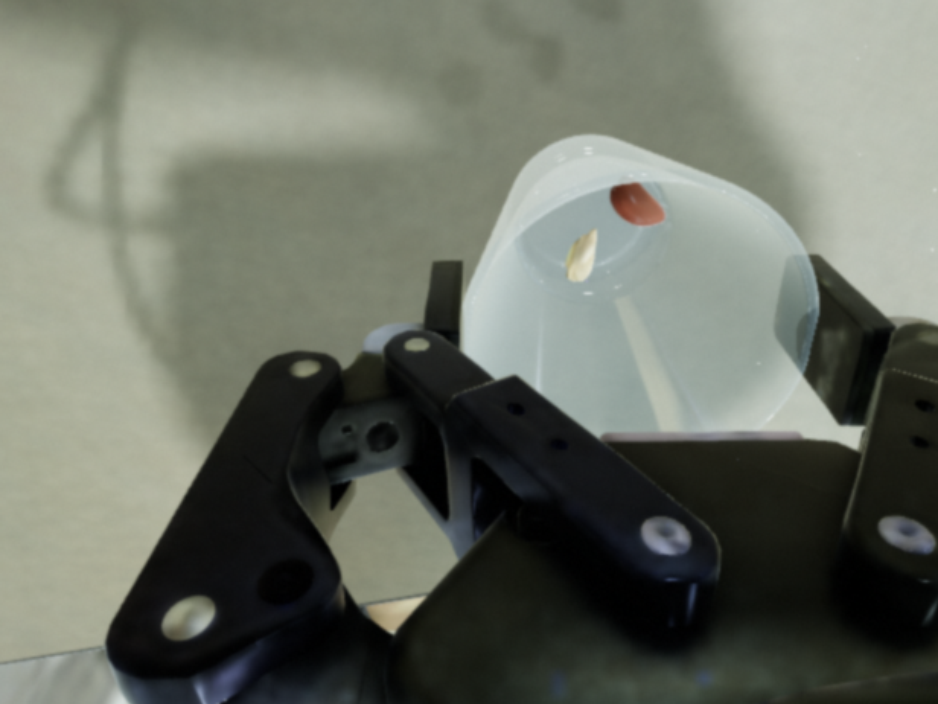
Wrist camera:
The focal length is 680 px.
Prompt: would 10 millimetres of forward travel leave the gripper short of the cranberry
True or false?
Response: True

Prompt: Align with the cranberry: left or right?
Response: Right.

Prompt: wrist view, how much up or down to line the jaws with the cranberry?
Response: Nudge it 6 millimetres up.

